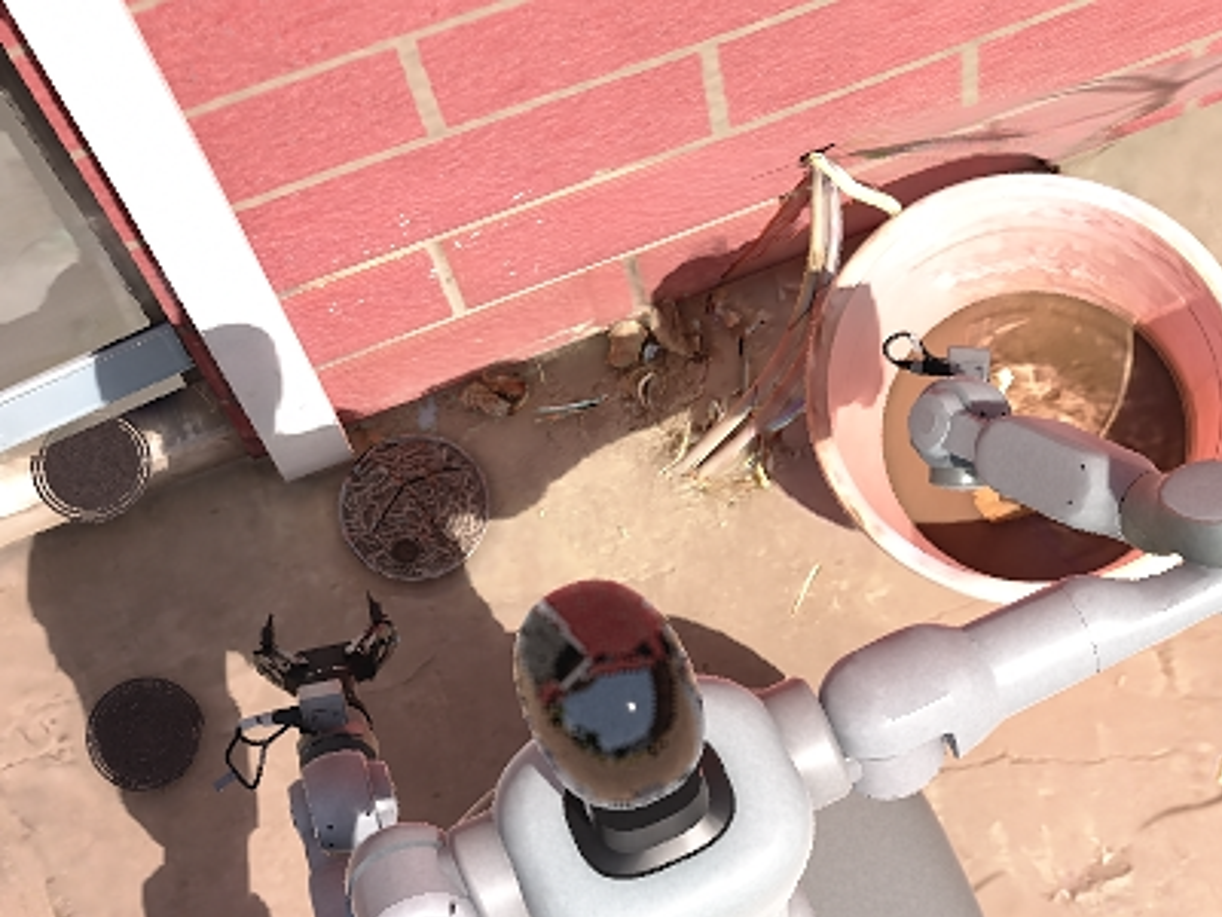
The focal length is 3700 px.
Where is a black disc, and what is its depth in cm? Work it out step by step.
Pixel: (132, 729)
Edges: (85, 735), (200, 735)
Size in pixels = 200 - 85 = 115 px
True size ≈ 12.2 cm
Depth = focal length * true size / size in pixels = 3700 * 12.2 / 115 = 392.5 cm
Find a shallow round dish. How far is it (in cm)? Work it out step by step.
Pixel: (450, 511)
Edges: (339, 507), (488, 507)
Size in pixels = 488 - 339 = 149 px
True size ≈ 15.9 cm
Depth = focal length * true size / size in pixels = 3700 * 15.9 / 149 = 394.8 cm
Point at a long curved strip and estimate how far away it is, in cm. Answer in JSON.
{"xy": [820, 203], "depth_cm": 383.9}
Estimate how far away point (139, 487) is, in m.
3.978
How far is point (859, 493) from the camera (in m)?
3.815
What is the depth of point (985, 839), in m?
3.920
